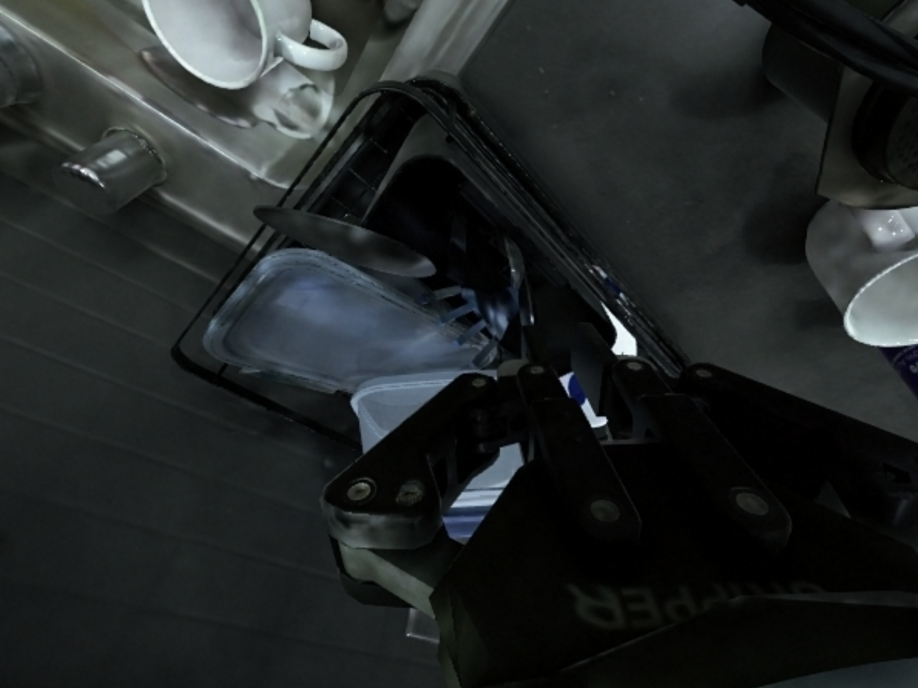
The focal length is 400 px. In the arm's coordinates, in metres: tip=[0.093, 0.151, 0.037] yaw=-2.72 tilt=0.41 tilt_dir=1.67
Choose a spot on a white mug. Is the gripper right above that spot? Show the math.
White mug: pixel (266, 20)
Spot straight below the gripper: (551, 262)
Error right in the picture ≈ -0.210 m
Error up in the picture ≈ 0.074 m
Picture right, in the arm's axes = (cos(yaw), sin(yaw)) = (cos(-2.72), sin(-2.72)) = (-0.912, -0.409)
Picture up, in the arm's axes = (-sin(yaw), cos(yaw)) = (0.409, -0.912)
Move = error right × picture right + error up × picture up = -0.210 × (-0.912, -0.409) + 0.074 × (0.409, -0.912) = (0.222, 0.018) m
Goal = tip + move = (0.093, 0.151) + (0.222, 0.018) = (0.315, 0.169) m
Distance to move = √(0.222² + 0.018²) = 0.223 m
Lined up (within 0.02 m)? 0.223 ≥ 0.02, so no
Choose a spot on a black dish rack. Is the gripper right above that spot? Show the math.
Black dish rack: pixel (437, 87)
Spot straight below the gripper: (551, 262)
Error right in the picture ≈ -0.071 m
Error up in the picture ≈ 0.055 m
Picture right, in the arm's axes = (cos(yaw), sin(yaw)) = (cos(-2.72), sin(-2.72)) = (-0.912, -0.409)
Picture up, in the arm's axes = (-sin(yaw), cos(yaw)) = (0.409, -0.912)
Move = error right × picture right + error up × picture up = -0.071 × (-0.912, -0.409) + 0.055 × (0.409, -0.912) = (0.087, -0.021) m
Goal = tip + move = (0.093, 0.151) + (0.087, -0.021) = (0.180, 0.130) m
Distance to move = √(0.087² + (-0.021)²) = 0.089 m
Lined up (within 0.02 m)? 0.089 ≥ 0.02, so no
